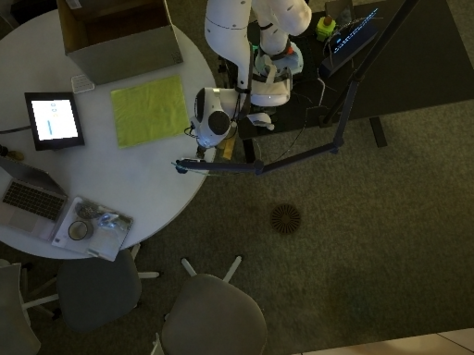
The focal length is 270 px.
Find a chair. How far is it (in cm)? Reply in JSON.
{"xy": [210, 300], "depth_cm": 139.1}
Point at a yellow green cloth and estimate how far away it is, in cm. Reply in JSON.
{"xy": [144, 105], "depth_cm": 136.3}
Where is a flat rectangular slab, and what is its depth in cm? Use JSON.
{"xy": [106, 236], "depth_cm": 122.9}
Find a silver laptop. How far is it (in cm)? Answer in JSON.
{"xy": [39, 215], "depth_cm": 124.5}
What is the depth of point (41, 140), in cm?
123.4
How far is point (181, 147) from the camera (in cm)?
131.9
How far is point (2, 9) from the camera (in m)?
1.54
